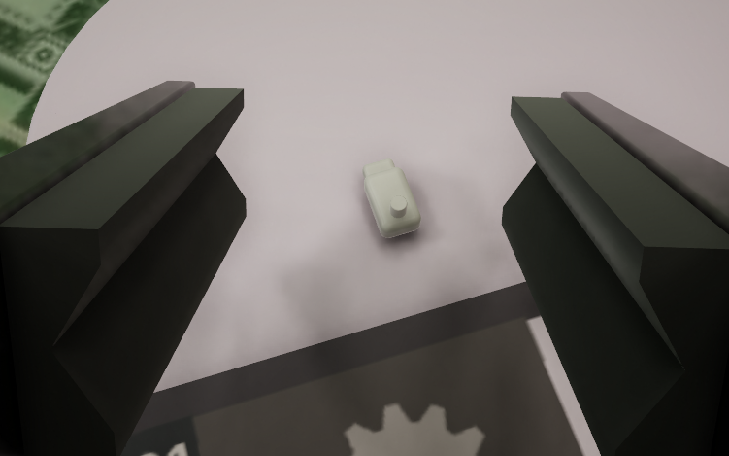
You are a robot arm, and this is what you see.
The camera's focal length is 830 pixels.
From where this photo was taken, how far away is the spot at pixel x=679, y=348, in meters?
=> 0.064
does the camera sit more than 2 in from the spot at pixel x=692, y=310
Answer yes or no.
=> yes
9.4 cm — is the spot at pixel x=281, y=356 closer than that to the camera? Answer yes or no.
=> no
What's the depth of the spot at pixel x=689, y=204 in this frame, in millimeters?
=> 72
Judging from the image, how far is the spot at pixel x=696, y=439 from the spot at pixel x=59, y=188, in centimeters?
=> 5.6
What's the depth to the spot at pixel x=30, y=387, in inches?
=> 2.6
